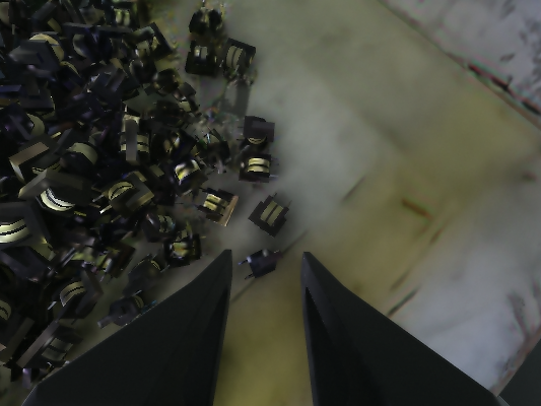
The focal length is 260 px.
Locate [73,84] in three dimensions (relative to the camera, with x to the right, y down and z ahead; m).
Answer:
(-0.087, -0.052, 0.117)

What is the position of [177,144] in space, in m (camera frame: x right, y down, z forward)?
(-0.043, -0.027, 0.121)

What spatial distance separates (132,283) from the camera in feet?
0.340

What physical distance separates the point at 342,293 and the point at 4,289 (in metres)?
0.124

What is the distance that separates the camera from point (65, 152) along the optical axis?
3.74 inches

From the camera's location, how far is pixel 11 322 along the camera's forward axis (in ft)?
0.305

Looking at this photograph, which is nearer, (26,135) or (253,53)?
(26,135)

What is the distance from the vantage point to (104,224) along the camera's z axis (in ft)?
0.367

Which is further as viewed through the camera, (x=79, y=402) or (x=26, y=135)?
(x=26, y=135)

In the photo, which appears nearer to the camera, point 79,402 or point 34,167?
point 79,402

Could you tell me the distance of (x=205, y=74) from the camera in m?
0.138

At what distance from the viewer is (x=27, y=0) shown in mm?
119

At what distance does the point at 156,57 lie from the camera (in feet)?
0.453

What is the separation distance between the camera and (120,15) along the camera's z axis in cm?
12.9

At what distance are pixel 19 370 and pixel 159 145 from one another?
0.104 meters

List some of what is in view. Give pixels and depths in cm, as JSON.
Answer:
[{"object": "coil", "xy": [263, 257], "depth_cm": 11.4}]

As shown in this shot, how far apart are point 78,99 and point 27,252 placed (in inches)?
2.38

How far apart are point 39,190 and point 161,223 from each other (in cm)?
4.4
